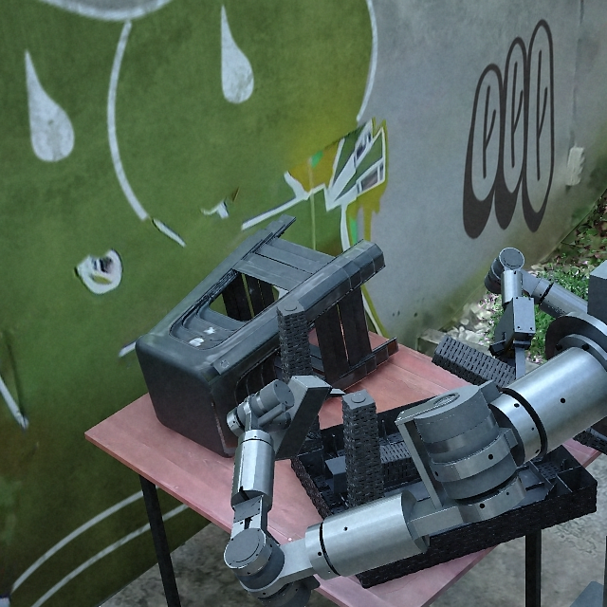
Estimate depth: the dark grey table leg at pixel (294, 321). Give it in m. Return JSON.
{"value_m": 2.5}
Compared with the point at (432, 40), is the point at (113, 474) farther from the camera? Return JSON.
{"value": false}
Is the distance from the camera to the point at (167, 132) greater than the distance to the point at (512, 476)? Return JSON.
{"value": true}
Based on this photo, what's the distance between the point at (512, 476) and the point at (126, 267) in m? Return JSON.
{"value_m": 1.6}
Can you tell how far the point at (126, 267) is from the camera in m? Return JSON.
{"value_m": 3.1}
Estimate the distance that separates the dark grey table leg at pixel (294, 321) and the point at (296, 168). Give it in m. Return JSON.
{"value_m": 1.1}
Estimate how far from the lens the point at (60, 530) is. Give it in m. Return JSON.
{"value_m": 3.2}
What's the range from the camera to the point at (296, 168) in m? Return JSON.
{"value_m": 3.5}
